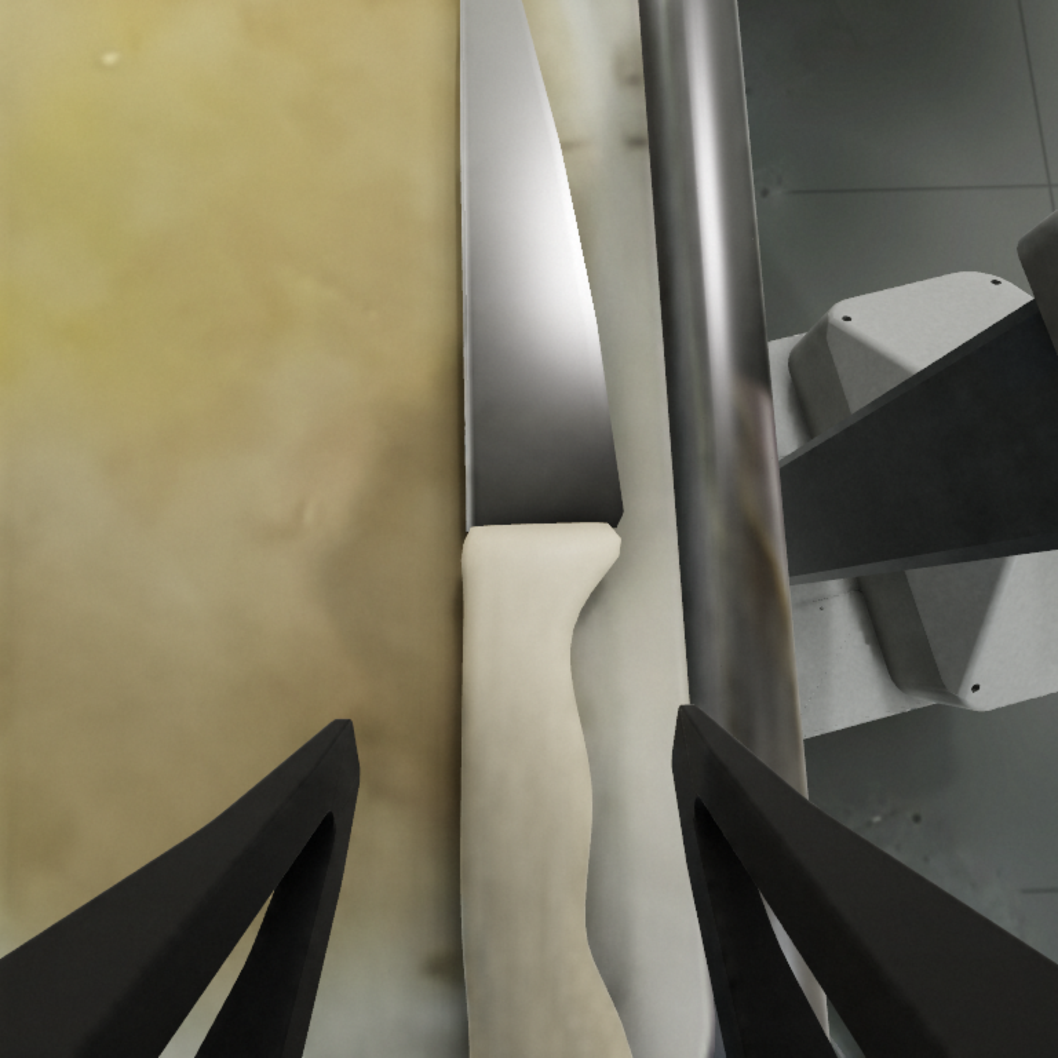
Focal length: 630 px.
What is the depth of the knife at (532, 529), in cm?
15.3
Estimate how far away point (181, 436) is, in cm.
17.0
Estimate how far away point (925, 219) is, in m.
1.142
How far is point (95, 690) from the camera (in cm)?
16.0
